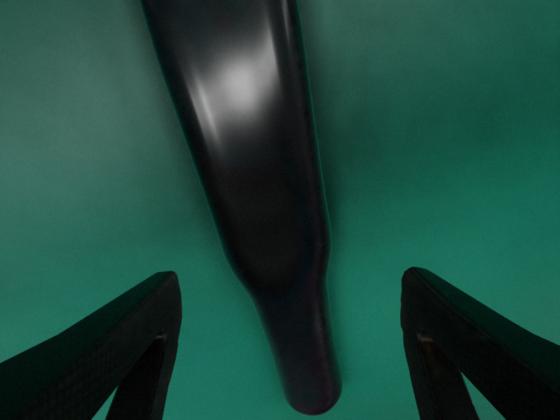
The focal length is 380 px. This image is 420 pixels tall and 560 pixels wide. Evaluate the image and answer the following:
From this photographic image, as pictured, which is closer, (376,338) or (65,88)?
(65,88)

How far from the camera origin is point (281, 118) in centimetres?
11.0

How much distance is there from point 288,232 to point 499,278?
11.8 cm

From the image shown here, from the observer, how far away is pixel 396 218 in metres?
0.156

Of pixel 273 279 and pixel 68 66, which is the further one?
pixel 273 279

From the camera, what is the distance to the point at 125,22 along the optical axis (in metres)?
0.108

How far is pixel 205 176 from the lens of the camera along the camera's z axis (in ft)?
0.392

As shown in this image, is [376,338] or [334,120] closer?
[334,120]

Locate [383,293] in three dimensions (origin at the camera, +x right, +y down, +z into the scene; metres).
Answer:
(0.049, 0.040, 0.178)

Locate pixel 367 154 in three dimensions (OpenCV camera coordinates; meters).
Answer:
(0.032, -0.021, 0.138)

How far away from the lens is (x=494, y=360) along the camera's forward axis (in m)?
0.055

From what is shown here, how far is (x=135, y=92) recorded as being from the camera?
0.387 feet

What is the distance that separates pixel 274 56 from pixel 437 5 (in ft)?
0.181

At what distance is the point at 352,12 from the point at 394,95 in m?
0.031

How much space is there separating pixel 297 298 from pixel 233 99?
0.080m

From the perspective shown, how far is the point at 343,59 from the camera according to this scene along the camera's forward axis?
12.0cm

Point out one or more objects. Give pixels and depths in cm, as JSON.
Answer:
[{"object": "black handle", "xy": [246, 79], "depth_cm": 10.3}]

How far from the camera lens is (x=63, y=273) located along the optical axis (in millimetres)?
151
